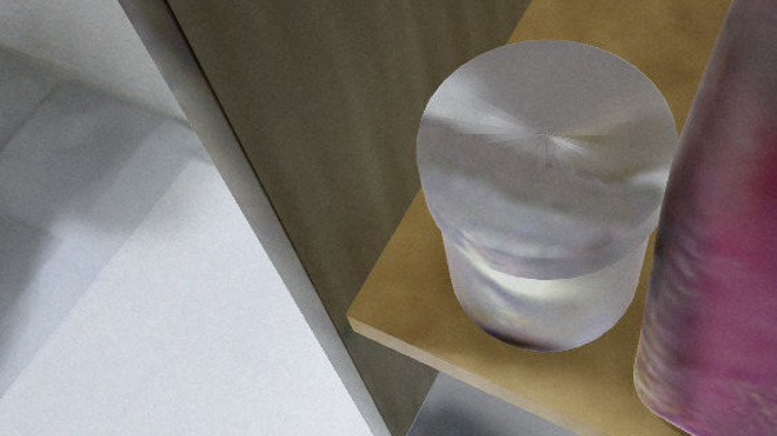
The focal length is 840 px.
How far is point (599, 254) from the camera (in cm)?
21.7
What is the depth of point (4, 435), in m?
0.887
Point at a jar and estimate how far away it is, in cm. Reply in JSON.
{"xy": [541, 124], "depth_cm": 23.2}
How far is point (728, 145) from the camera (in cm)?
13.6
